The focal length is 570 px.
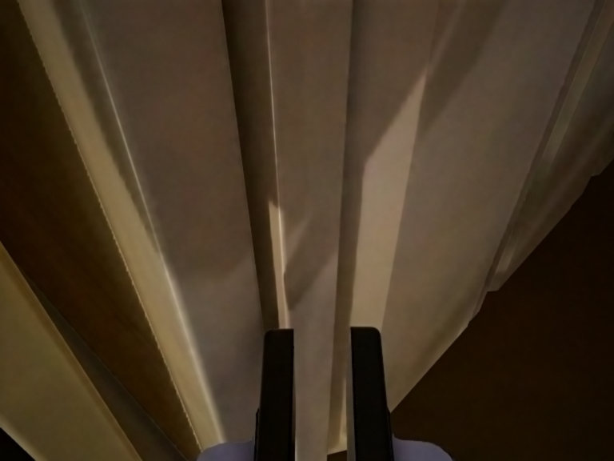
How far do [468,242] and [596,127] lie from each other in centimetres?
14.1

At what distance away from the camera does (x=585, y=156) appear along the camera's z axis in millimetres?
347

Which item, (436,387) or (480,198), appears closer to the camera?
(480,198)

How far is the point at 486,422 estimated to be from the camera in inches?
16.56

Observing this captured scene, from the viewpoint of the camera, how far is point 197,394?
0.466 ft

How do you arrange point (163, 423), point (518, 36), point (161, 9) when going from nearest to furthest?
point (161, 9), point (518, 36), point (163, 423)

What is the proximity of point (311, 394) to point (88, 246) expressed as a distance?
88 millimetres

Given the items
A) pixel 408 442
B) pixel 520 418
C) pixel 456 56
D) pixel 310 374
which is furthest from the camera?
pixel 520 418

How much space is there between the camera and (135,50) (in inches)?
2.77

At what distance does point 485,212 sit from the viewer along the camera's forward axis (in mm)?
236

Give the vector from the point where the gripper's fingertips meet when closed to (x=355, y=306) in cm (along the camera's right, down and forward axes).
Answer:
(1.4, -0.4, 6.0)

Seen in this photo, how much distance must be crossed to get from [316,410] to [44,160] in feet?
0.42

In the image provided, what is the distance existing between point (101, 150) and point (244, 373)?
0.08 m

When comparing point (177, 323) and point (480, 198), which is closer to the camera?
point (177, 323)

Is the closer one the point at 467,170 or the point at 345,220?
the point at 345,220

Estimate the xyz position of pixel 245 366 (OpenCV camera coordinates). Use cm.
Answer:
(-1.5, 3.4, 14.2)

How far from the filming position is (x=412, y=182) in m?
0.16

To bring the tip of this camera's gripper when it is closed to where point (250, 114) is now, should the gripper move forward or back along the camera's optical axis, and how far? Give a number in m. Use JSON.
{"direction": "back", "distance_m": 0.036}

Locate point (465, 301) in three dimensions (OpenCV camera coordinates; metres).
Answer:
(0.085, 0.038, 0.306)

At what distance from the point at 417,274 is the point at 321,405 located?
6.0 centimetres

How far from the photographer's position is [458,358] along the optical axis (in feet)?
1.48

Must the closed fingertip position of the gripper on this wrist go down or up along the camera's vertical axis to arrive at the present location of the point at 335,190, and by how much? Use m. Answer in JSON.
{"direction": "up", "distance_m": 0.039}

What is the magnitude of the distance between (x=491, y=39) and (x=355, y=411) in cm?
9.9

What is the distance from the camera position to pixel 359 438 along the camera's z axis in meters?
0.11

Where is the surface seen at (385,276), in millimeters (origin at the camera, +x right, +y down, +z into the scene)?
(26, 15, 188)

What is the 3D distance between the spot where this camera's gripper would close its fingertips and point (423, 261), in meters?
0.08

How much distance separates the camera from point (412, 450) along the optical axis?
10.9 centimetres
